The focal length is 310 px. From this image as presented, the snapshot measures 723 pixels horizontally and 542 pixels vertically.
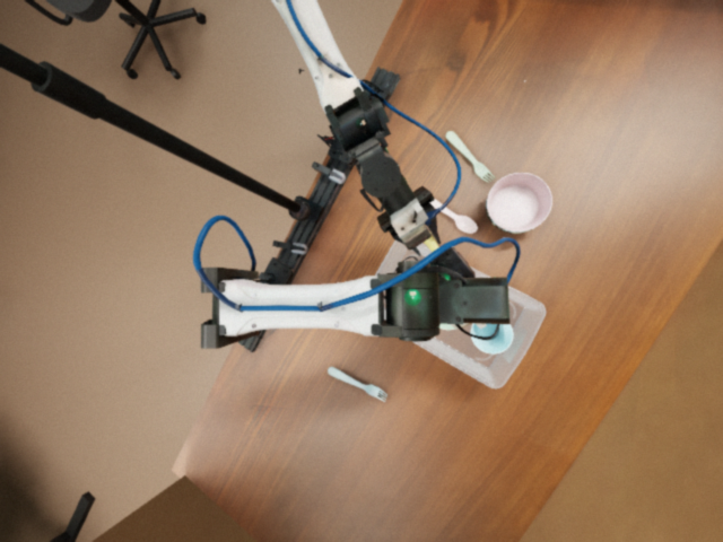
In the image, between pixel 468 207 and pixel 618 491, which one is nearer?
pixel 618 491

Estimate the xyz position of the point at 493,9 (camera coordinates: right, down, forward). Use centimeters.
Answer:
(30.5, -60.7, 70.9)

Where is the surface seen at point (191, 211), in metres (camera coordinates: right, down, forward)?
(-1.019, -0.355, 1.830)

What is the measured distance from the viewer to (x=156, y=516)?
73.1cm

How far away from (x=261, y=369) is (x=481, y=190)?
71.1 cm

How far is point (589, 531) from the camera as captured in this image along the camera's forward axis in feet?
1.619

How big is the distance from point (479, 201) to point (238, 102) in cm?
168.8

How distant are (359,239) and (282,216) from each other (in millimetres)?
1019

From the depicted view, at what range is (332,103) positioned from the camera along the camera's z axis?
44.0 cm

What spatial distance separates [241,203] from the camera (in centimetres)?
173.9

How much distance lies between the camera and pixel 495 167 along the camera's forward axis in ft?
2.254

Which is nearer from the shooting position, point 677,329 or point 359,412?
point 677,329

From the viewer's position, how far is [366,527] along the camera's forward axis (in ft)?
2.351

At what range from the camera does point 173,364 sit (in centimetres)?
180.0

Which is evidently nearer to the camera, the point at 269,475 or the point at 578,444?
the point at 578,444

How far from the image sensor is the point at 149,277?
1887 millimetres

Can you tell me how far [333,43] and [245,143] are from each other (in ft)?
5.073
